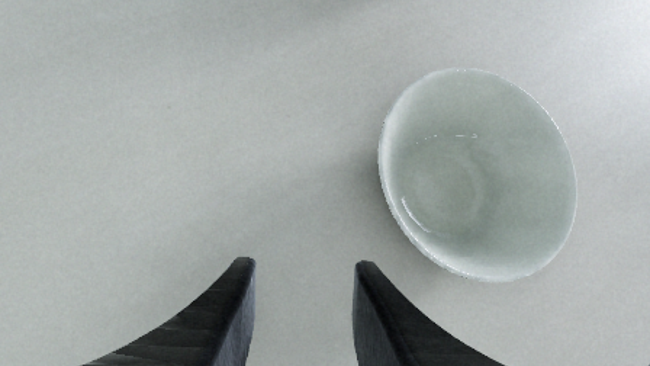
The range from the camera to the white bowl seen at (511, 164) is 11.3 inches.
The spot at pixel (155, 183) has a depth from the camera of 9.8 inches.
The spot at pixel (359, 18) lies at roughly 12.4 inches from the camera.
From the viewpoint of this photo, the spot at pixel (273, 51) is 11.4 inches away.
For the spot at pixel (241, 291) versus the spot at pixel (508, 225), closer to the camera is the spot at pixel (241, 291).
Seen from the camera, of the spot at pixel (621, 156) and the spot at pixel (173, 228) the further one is the spot at pixel (621, 156).
